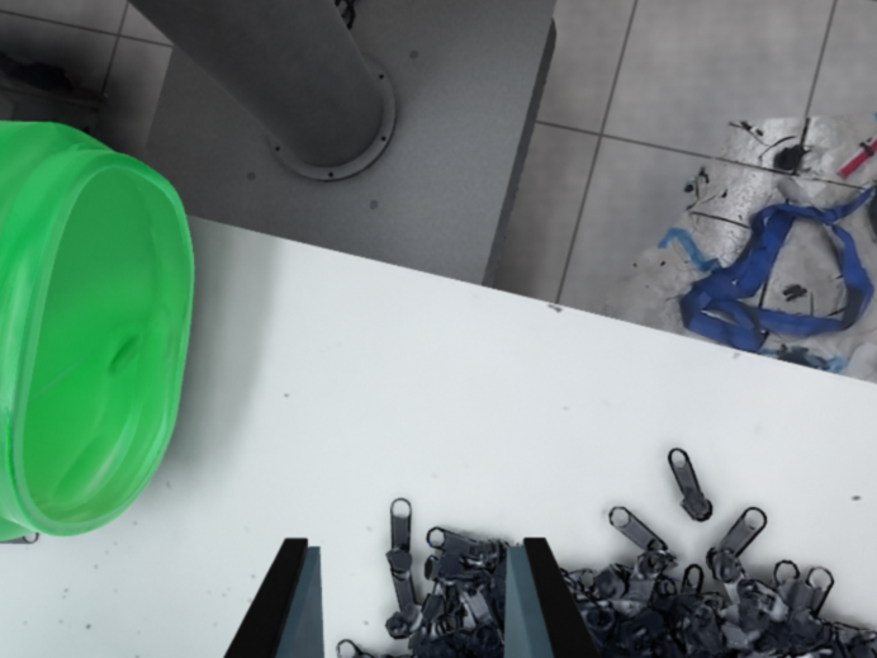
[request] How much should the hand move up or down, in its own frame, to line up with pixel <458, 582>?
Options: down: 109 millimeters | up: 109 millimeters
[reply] down: 109 millimeters
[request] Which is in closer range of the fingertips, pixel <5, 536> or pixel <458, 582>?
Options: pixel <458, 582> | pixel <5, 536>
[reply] pixel <458, 582>
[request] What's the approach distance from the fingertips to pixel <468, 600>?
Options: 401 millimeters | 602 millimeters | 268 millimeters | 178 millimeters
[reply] 178 millimeters
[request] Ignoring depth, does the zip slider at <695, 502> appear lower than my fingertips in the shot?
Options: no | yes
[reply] no
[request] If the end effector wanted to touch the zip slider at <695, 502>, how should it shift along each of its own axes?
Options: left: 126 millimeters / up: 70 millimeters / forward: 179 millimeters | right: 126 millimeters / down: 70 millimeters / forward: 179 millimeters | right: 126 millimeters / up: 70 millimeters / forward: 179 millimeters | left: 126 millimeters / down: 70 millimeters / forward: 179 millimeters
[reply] right: 126 millimeters / down: 70 millimeters / forward: 179 millimeters
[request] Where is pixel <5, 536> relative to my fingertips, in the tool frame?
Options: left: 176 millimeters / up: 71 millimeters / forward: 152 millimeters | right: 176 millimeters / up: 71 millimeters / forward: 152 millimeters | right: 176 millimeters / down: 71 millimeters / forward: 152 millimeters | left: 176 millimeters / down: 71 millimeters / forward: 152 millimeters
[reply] left: 176 millimeters / down: 71 millimeters / forward: 152 millimeters
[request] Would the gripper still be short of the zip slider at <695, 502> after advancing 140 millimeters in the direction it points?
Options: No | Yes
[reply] Yes
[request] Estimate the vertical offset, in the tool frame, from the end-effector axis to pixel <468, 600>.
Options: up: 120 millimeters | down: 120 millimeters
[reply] down: 120 millimeters
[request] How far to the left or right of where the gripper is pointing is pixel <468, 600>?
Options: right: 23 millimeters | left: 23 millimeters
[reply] right: 23 millimeters
